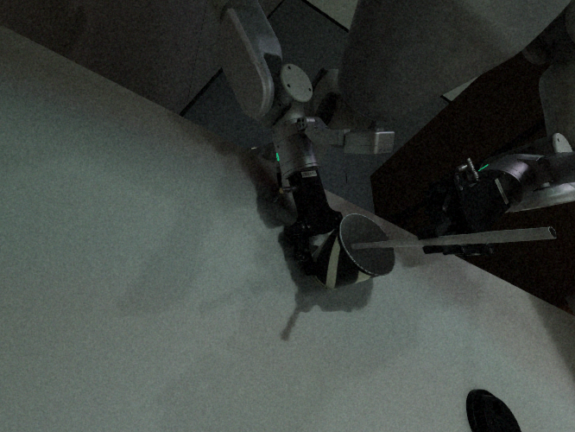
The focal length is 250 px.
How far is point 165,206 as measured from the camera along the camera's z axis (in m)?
0.322

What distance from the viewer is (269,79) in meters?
0.344

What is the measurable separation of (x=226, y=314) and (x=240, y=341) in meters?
0.033

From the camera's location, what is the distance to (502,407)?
0.384 m

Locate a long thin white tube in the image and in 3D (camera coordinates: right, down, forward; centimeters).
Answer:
(460, 240), at (13.9, 2.0, 21.1)

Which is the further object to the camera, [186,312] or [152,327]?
[186,312]

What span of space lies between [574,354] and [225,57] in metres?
0.960

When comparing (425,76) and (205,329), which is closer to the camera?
(205,329)

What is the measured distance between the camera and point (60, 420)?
0.182 meters

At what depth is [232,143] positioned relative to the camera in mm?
450

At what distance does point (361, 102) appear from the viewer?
58.0 centimetres

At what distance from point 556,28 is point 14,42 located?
3.016 ft

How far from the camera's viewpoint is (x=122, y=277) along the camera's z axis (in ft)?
0.835

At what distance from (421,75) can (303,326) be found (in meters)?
0.491

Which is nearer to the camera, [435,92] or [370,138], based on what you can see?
[370,138]

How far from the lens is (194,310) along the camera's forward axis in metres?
0.271

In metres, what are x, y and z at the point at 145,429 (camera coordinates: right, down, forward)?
(-0.121, 0.181, 0.202)

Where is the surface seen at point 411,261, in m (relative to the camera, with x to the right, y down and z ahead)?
(0.242, 0.091, 0.508)
